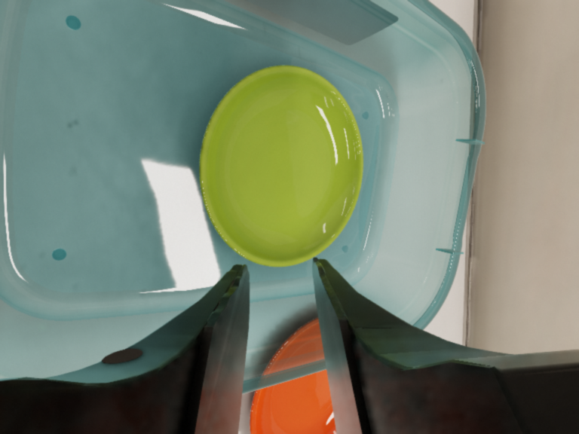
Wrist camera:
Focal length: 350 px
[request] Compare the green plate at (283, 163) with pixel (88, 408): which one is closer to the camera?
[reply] pixel (88, 408)
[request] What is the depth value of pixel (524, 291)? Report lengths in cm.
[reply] about 48 centimeters
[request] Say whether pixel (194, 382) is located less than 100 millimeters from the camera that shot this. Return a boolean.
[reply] true
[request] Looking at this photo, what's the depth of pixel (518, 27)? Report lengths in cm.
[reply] about 41 centimeters
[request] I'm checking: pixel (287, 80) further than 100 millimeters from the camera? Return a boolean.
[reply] true
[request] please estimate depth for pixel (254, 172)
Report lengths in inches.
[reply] about 10 inches
